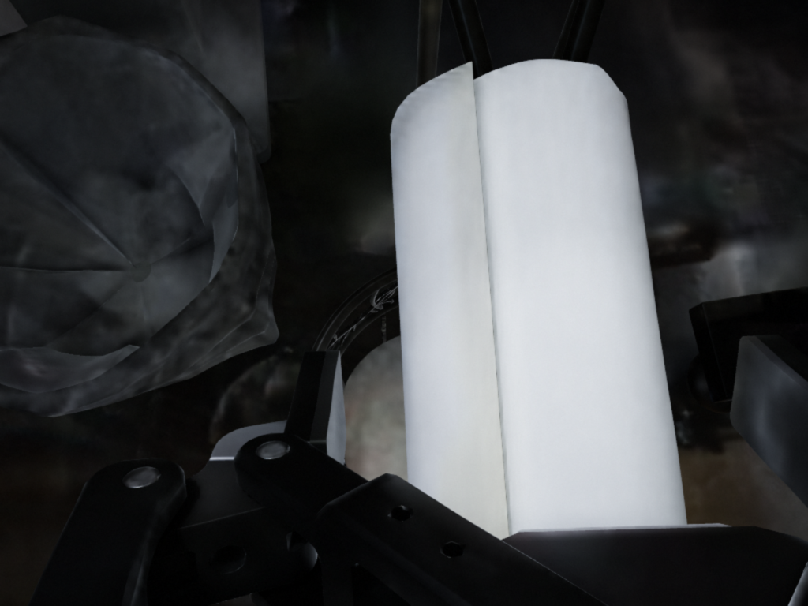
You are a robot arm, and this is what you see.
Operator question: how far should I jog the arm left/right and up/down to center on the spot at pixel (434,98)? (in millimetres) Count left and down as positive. (+22, -58)
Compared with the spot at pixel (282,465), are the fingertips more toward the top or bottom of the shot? top
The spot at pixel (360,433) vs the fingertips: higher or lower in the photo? lower
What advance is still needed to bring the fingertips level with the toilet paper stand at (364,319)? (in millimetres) 249
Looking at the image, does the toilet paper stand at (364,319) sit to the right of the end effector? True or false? false
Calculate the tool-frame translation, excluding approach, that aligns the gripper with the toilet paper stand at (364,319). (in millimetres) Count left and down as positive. (+47, +89)
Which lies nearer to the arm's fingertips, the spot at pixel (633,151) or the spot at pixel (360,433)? spot at pixel (633,151)
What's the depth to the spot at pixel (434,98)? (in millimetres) 157
